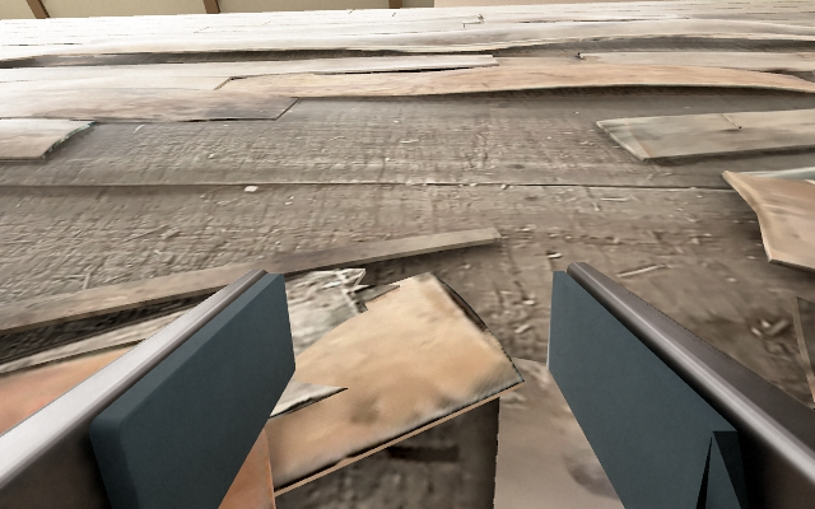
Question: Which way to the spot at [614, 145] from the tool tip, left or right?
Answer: right

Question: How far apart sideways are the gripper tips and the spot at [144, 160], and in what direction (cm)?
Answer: Close to 23.9 cm left.

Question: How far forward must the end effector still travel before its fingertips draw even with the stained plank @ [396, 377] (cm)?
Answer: About 5.3 cm along the axis.

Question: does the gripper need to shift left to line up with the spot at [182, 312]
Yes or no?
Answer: Yes.

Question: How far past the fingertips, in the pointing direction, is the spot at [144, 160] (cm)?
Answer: That'd be 26.5 cm.

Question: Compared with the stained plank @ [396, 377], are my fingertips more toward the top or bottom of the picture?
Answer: The fingertips are closer to the top edge than the stained plank @ [396, 377].

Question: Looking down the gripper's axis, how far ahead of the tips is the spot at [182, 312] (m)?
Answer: 0.084 m forward.

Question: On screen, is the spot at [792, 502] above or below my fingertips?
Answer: In the image, the spot at [792, 502] is below the fingertips.

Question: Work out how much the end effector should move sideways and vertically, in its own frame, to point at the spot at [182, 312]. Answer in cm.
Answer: It's 10.5 cm left and 3.8 cm down.

